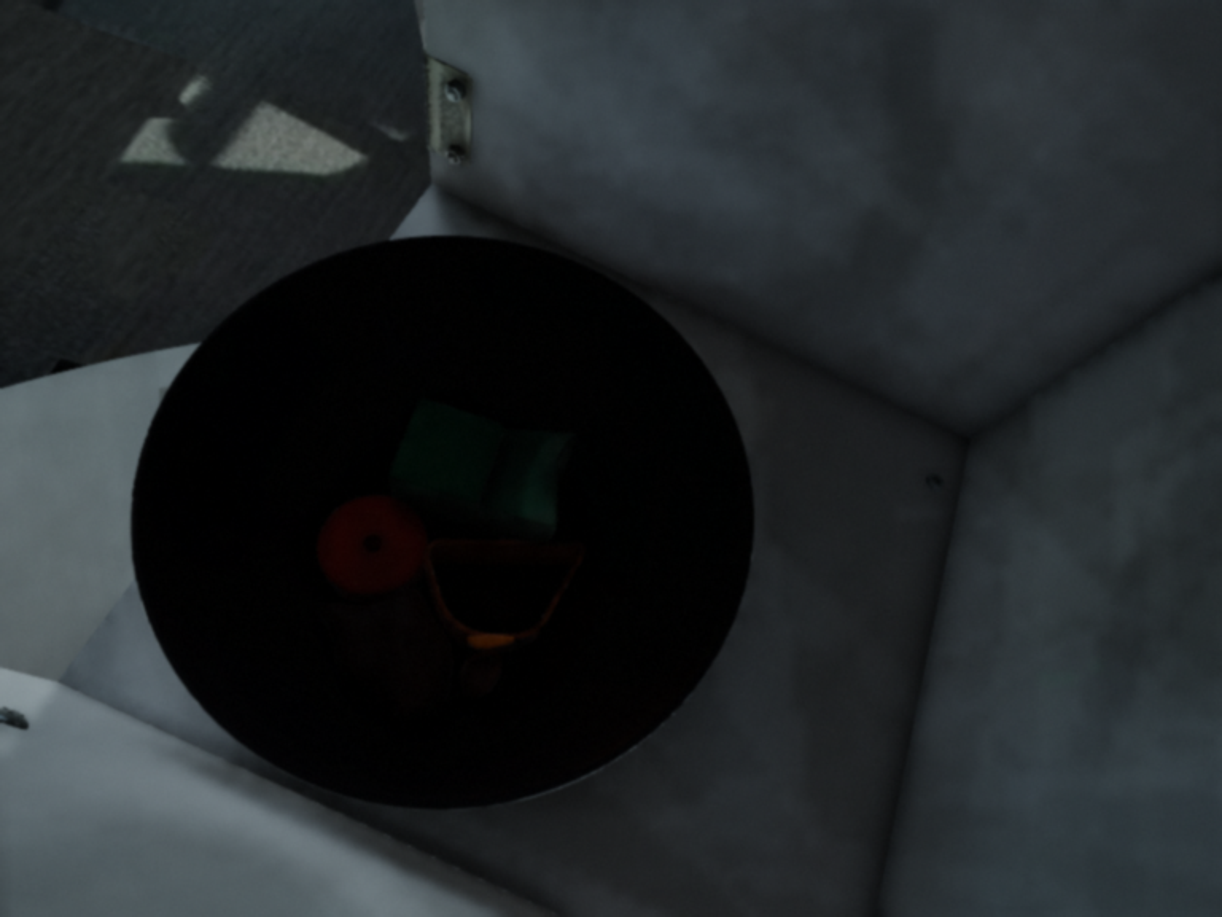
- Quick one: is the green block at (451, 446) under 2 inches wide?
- yes
